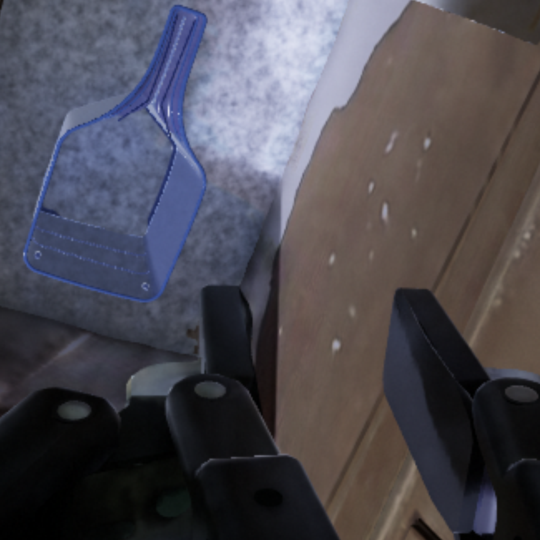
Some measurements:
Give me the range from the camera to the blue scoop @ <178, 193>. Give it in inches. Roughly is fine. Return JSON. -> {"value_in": 17}
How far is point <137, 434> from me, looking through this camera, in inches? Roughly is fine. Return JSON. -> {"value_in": 5}
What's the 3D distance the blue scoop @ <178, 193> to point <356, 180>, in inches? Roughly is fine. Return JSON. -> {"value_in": 4}
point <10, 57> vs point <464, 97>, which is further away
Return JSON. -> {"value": "point <10, 57>"}
